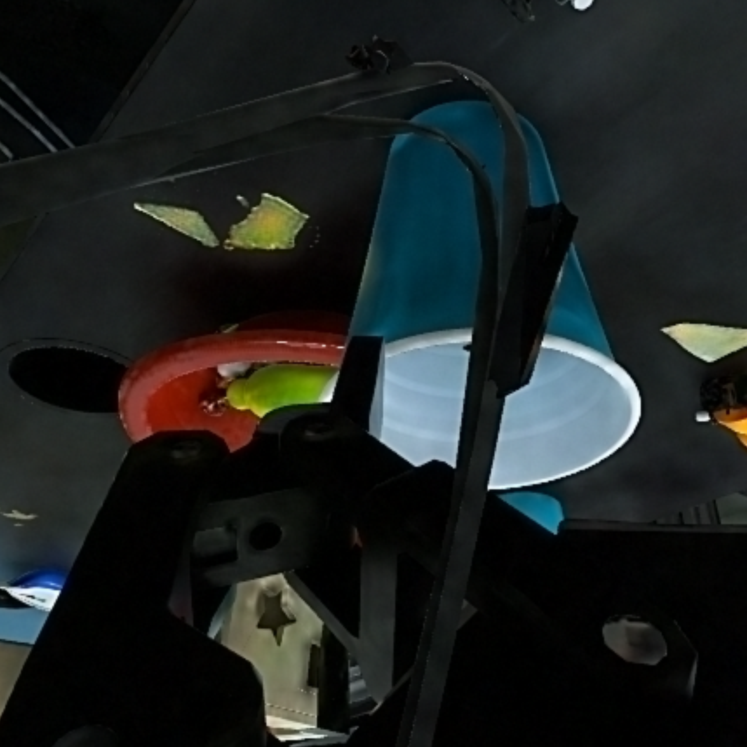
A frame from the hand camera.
Q: My fingers need to get to the orange toy at <744, 396>. Left or right, up or down, forward or back, by how much each in inches?
A: 6 inches right; 5 inches down; 8 inches forward
Q: Lateral offset direction of point <49, 432> relative to the TCP: left or right?
A: Left
Q: Would the gripper still be short of point <49, 432> after advancing 4 inches in the direction it points?
A: Yep
